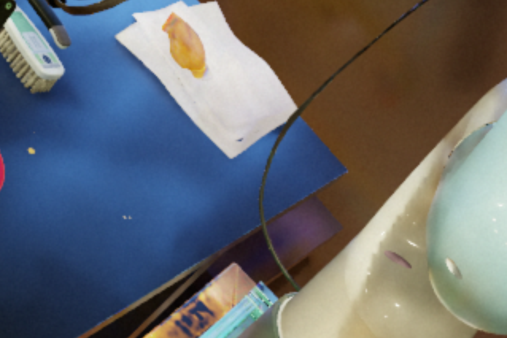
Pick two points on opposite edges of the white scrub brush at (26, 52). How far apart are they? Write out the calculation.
Actual span: about 4.4 cm
Edges: (9, 65), (44, 39)
Apparent span = sqrt((44 - 9)^2 + (65 - 39)^2) = 44 px
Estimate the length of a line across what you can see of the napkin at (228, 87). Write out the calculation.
Actual span: about 18.8 cm
Edges: (157, 10), (268, 131)
Apparent span = sqrt((268 - 157)^2 + (131 - 10)^2) = 164 px
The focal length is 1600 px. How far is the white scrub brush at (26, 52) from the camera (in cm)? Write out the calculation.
Depth = focal length * actual span / apparent span = 1600 * 4.4 / 44 = 160.0 cm
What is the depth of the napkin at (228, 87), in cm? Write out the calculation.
Depth = focal length * actual span / apparent span = 1600 * 18.8 / 164 = 183.4 cm
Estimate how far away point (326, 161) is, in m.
1.861
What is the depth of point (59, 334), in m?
1.367
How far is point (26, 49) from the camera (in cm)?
155.6
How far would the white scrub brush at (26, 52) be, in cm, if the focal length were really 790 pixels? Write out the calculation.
Depth = focal length * actual span / apparent span = 790 * 4.4 / 44 = 79.0 cm
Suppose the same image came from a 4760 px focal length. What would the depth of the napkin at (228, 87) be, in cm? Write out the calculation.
Depth = focal length * actual span / apparent span = 4760 * 18.8 / 164 = 545.7 cm
